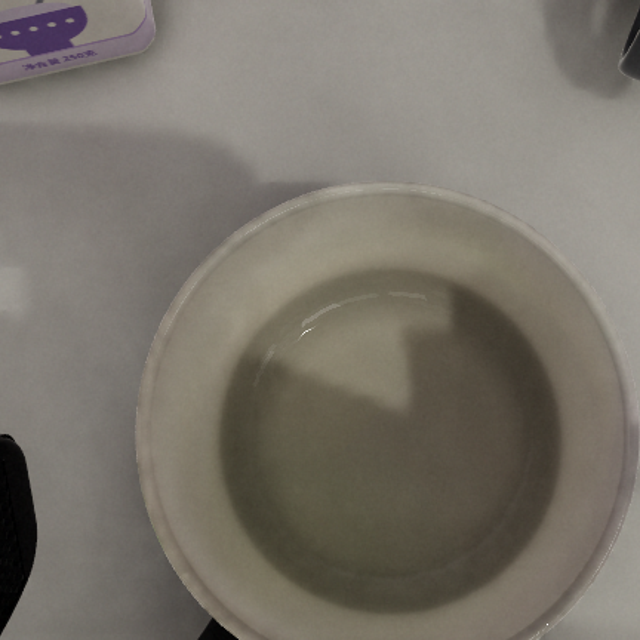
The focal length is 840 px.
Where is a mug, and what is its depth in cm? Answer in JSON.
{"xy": [340, 427], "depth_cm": 22.0}
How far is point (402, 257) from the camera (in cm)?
20.0
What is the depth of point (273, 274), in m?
0.178
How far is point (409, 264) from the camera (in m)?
0.208
